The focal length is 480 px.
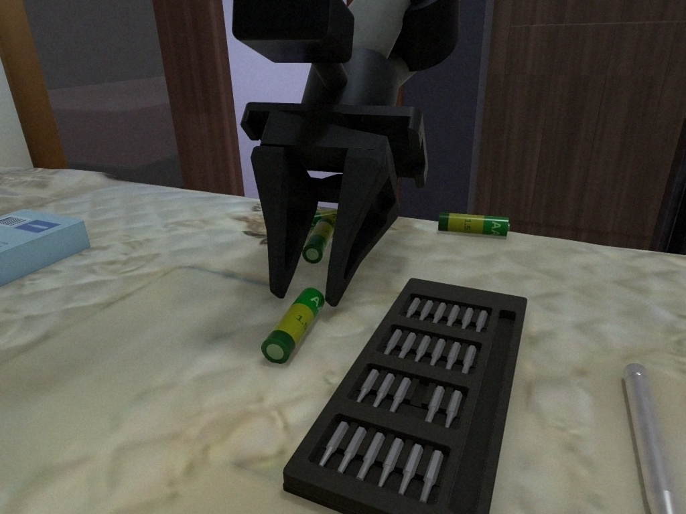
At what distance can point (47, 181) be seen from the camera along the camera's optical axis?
49.2cm

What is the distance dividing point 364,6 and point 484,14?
1342 millimetres

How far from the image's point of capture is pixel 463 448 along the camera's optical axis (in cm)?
16.8

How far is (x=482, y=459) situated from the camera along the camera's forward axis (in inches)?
6.44

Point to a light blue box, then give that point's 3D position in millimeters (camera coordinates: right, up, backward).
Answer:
[55, 233], at (-194, 16, -322)

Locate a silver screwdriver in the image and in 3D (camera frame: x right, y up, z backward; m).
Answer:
(648,430), at (0.107, -0.061, -0.168)

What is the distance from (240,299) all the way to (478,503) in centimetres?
17.2

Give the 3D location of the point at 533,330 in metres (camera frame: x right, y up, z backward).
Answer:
(0.096, -0.037, -0.240)

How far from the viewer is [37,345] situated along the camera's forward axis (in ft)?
0.779

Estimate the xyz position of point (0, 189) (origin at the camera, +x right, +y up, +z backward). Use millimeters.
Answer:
(-342, 67, -476)

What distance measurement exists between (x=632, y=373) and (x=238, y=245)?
251mm

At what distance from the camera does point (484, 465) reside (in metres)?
0.155

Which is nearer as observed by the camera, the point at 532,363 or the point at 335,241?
the point at 532,363

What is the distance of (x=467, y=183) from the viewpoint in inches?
64.21

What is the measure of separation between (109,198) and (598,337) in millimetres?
423

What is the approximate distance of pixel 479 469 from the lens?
16.0 centimetres

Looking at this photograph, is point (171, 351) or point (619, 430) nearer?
point (619, 430)

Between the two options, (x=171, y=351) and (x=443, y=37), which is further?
(x=443, y=37)

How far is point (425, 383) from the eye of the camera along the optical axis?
0.197 metres
